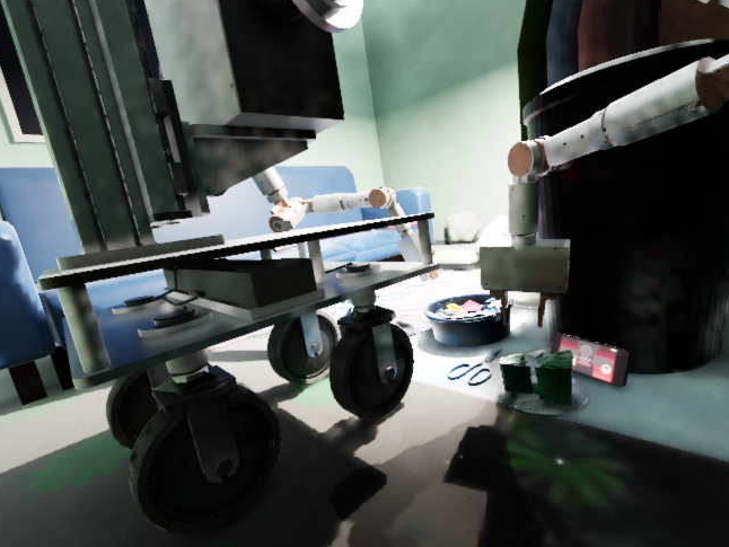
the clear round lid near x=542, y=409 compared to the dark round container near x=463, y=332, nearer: the clear round lid
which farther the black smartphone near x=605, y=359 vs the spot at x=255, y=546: the black smartphone near x=605, y=359
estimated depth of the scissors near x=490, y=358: 33 inches
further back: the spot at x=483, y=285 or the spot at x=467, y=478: the spot at x=483, y=285
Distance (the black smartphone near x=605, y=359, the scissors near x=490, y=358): 10 inches
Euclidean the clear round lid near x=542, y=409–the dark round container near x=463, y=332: 13 inches
